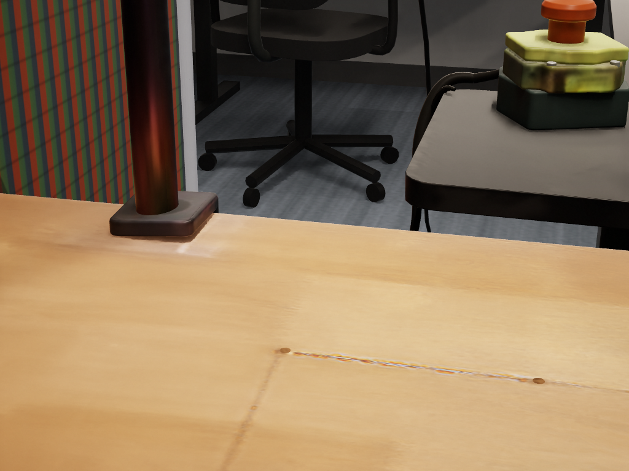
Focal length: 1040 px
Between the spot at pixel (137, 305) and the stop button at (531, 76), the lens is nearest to the spot at pixel (137, 305).
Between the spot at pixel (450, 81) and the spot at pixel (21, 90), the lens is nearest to the spot at pixel (450, 81).
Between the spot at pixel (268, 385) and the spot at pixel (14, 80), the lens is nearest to the spot at pixel (268, 385).
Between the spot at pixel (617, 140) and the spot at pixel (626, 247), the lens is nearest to the spot at pixel (617, 140).
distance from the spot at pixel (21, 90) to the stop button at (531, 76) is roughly 62.2 cm
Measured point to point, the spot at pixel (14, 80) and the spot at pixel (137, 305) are 74.5 cm apart.
